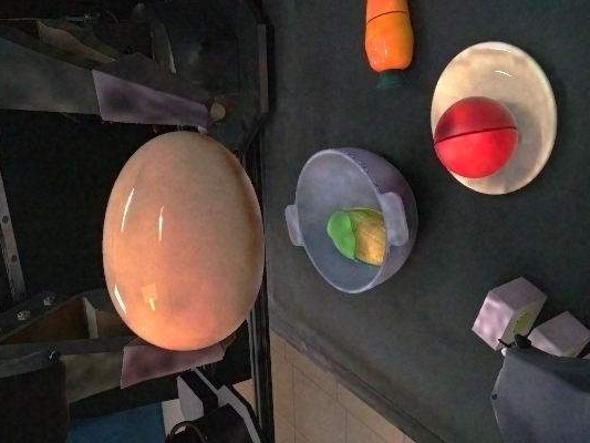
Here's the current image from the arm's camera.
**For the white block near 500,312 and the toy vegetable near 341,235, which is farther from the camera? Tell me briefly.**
The toy vegetable, by depth.

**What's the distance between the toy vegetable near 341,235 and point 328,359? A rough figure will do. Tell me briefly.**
21 cm or so.

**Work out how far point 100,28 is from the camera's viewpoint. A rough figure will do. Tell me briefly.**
Somewhere near 55 cm.

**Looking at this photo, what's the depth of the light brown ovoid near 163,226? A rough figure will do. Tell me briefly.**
Roughly 14 cm.

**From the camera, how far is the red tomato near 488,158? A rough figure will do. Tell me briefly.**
Maybe 35 cm.

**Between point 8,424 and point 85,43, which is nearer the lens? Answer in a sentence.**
That's point 8,424.

